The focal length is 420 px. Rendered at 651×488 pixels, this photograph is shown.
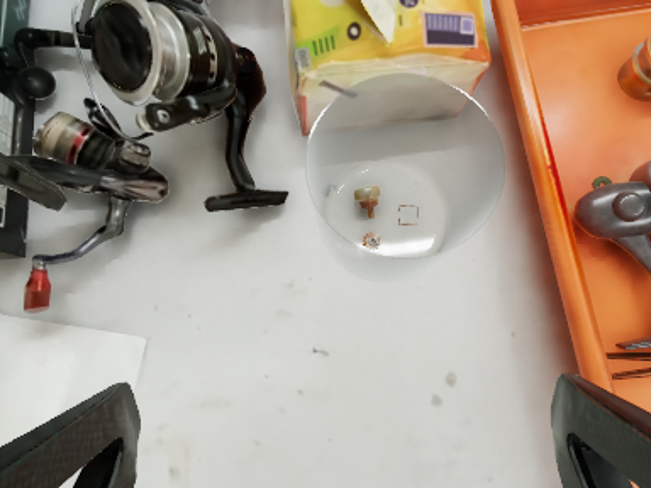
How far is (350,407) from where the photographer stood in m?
0.24

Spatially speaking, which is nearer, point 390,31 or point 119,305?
point 390,31

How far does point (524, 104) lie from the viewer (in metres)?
0.23

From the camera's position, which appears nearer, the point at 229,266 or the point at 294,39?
the point at 294,39

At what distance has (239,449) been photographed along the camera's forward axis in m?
0.24

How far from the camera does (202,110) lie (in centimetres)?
22.4

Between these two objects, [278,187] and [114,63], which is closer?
[114,63]

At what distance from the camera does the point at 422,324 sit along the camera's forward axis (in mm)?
250

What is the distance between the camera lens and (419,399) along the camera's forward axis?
24.1 cm

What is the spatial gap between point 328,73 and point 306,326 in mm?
143

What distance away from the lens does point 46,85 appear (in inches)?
11.07

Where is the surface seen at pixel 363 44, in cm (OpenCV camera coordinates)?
(2.0, -10.4, 22.2)

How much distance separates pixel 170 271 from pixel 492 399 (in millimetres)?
205

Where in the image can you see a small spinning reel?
(38, 177)

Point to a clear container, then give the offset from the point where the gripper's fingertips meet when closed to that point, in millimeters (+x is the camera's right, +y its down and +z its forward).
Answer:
[402,139], offset (41, -96, 143)

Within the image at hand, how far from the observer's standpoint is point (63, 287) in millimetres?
265

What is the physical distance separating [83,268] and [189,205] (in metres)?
0.08

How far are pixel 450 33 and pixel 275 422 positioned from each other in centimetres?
23.3

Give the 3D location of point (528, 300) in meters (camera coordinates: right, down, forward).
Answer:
(0.119, 0.034, 0.250)
